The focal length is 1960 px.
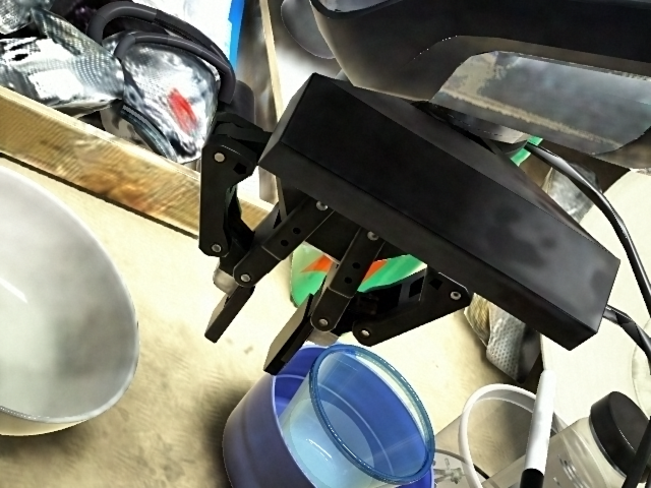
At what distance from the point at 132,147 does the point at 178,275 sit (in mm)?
77

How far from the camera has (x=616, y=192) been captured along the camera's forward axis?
1.233 metres

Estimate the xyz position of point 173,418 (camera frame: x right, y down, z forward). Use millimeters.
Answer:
(-76, 87, 979)

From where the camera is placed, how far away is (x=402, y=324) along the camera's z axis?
2.799ft

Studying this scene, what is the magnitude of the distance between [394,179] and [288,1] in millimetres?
574

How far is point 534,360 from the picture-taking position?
1.211m

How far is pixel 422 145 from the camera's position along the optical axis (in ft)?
2.386

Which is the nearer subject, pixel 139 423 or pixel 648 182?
pixel 139 423

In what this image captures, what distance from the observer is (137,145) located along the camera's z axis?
40.21 inches

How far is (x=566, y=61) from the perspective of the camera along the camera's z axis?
0.549 metres

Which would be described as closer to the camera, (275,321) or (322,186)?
(322,186)

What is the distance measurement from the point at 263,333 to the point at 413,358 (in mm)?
119

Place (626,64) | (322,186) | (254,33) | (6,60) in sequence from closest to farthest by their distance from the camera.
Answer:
(626,64) < (322,186) < (6,60) < (254,33)

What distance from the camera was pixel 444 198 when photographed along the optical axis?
0.722m

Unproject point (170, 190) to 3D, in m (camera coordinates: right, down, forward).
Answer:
(-0.083, -0.028, 1.043)

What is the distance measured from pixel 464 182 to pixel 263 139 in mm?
124

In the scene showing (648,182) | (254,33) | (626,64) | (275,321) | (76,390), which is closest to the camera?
(626,64)

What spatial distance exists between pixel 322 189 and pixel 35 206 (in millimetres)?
259

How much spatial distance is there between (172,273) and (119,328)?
0.125m

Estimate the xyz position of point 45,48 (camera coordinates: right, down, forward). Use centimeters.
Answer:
(-14.7, -10.3, 102.9)

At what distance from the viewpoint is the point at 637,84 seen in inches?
24.51

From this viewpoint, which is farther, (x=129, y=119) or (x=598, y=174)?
(x=598, y=174)

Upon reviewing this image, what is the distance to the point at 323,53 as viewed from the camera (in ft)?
4.174
